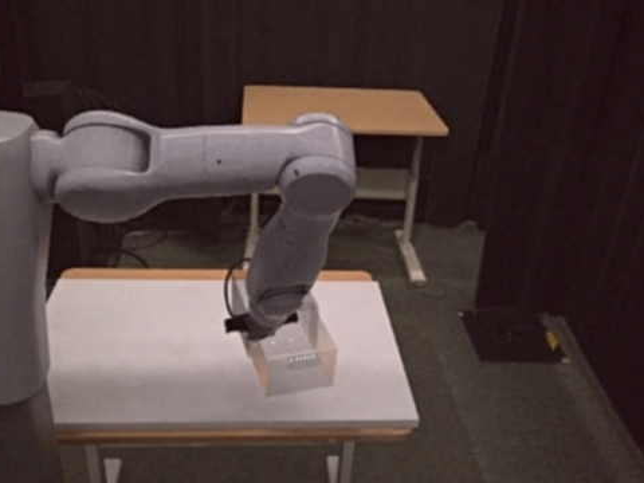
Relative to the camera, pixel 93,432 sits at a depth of 4.0 feet.
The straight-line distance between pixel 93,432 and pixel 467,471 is 4.2 feet.
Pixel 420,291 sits 9.8 feet from the camera.
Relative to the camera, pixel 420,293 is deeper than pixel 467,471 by 3.0 feet.
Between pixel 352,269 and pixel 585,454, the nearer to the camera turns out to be pixel 585,454.
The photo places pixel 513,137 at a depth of 8.3 feet.
